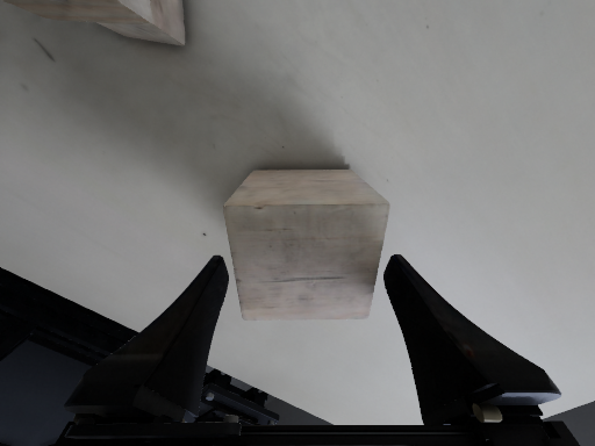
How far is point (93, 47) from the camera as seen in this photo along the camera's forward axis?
13.5 centimetres

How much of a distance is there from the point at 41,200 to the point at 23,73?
3.82 inches

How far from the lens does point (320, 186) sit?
125 millimetres

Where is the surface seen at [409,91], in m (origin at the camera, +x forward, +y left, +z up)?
(0.147, -0.079, 0.093)

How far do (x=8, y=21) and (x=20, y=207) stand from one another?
5.45 inches

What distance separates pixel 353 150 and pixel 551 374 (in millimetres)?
438

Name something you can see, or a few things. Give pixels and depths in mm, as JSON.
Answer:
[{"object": "wooden cube", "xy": [332, 222], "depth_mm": 102}]

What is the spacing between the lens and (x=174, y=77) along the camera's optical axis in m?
0.143

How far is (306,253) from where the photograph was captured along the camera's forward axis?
0.361 ft

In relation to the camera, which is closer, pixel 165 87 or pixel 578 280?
pixel 165 87

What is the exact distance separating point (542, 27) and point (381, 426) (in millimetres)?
239

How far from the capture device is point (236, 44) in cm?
13.5

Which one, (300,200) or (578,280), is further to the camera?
(578,280)

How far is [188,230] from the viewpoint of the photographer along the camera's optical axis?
0.636 ft

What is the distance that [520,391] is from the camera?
61 millimetres

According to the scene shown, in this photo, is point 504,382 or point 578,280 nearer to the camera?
point 504,382

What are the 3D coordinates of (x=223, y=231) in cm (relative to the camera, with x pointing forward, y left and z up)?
(19.5, 6.9, -0.8)

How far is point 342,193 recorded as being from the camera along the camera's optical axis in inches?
4.43
